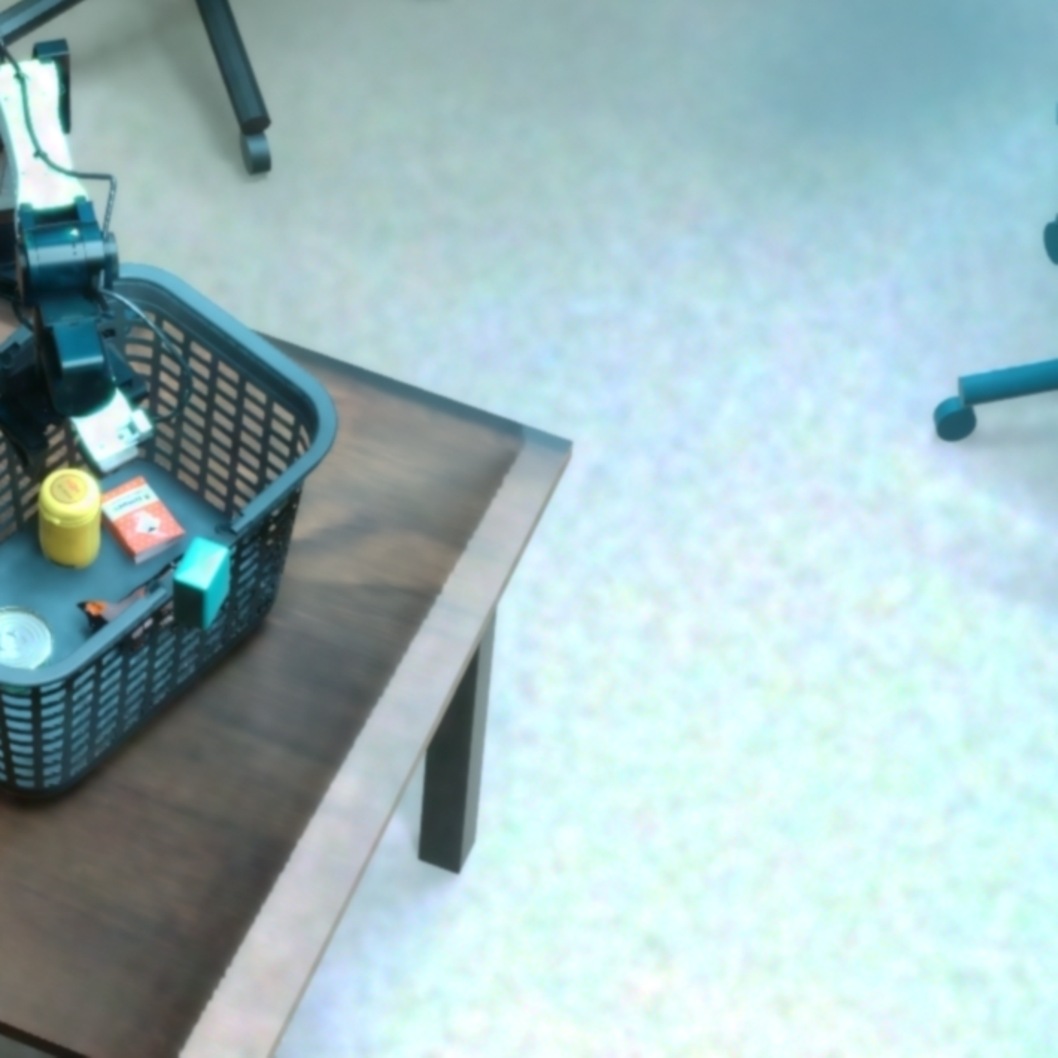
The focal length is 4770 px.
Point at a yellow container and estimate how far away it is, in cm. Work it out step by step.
Location: (67, 498)
Edge pixels: (40, 519), (99, 519)
Apparent size = 99 - 40 = 59 px
True size: about 5.5 cm
Depth = focal length * true size / apparent size = 4770 * 5.5 / 59 = 444.7 cm
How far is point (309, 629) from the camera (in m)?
4.49
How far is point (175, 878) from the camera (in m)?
4.32
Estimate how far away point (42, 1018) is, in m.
4.23
